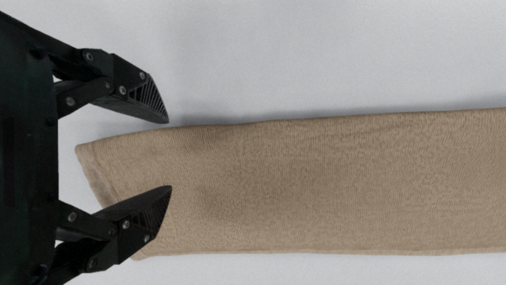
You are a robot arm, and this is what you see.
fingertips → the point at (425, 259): 325 millimetres
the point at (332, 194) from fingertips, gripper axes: 165 millimetres right, then 44 millimetres down, then 33 millimetres forward
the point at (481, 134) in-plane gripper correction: 287 millimetres right, then 18 millimetres up
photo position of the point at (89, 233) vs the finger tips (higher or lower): lower
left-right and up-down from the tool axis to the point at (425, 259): 288 millimetres right, then 129 millimetres down
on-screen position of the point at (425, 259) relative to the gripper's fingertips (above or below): below
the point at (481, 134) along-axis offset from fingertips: 5 millimetres
